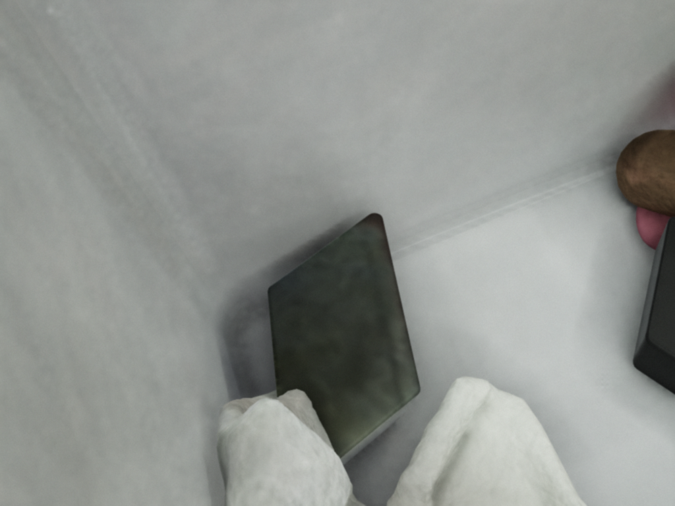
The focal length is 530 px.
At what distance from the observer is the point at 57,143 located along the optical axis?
86 millimetres

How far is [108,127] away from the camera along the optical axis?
0.10 m

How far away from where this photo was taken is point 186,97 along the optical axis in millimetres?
108

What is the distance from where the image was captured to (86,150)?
0.10 m

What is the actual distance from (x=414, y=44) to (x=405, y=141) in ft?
0.11

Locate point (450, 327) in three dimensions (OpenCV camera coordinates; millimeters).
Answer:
(38, 25, 179)

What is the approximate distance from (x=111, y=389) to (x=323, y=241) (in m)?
0.11

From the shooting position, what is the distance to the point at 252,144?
0.13 meters

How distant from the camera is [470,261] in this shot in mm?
191

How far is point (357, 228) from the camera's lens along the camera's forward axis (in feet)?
0.50

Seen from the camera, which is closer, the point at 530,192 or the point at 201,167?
the point at 201,167

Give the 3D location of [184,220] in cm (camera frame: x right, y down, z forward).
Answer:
(-3.9, -0.8, 13.5)

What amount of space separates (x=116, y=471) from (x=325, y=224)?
0.11 m

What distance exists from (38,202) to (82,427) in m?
0.03

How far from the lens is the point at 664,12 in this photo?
152 mm

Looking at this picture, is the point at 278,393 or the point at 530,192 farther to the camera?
the point at 530,192

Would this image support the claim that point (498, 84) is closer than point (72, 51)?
No
